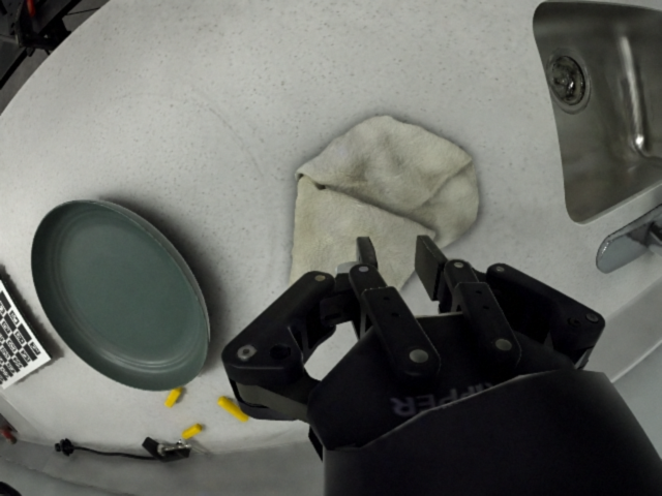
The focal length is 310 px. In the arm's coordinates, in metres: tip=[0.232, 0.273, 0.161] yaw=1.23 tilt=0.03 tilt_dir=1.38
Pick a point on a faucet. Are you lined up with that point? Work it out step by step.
Faucet: at (617, 247)
Where the gripper would land: (367, 206)
Error right in the picture ≈ 0.355 m
Error up in the picture ≈ -0.056 m
Picture right, in the arm's axes = (cos(yaw), sin(yaw)) = (cos(1.23), sin(1.23)) = (0.334, 0.942)
Picture up, in the arm's axes = (-sin(yaw), cos(yaw)) = (-0.942, 0.334)
Move = error right × picture right + error up × picture up = 0.355 × (0.334, 0.942) + (-0.056) × (-0.942, 0.334) = (0.171, 0.316) m
New position = tip + move = (0.232, 0.273) + (0.171, 0.316) = (0.403, 0.589) m
Distance to move = √(0.171² + 0.316²) = 0.359 m
Lined up (within 0.02 m)? 0.359 ≥ 0.02, so no
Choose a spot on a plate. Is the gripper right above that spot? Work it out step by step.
Plate: at (151, 316)
Where the gripper would land: (367, 206)
Error right in the picture ≈ -0.241 m
Error up in the picture ≈ -0.117 m
Picture right, in the arm's axes = (cos(yaw), sin(yaw)) = (cos(1.23), sin(1.23)) = (0.334, 0.942)
Picture up, in the arm's axes = (-sin(yaw), cos(yaw)) = (-0.942, 0.334)
Move = error right × picture right + error up × picture up = -0.241 × (0.334, 0.942) + (-0.117) × (-0.942, 0.334) = (0.030, -0.266) m
New position = tip + move = (0.232, 0.273) + (0.030, -0.266) = (0.262, 0.007) m
Distance to move = √(0.030² + (-0.266)²) = 0.268 m
Lined up (within 0.02 m)? 0.268 ≥ 0.02, so no
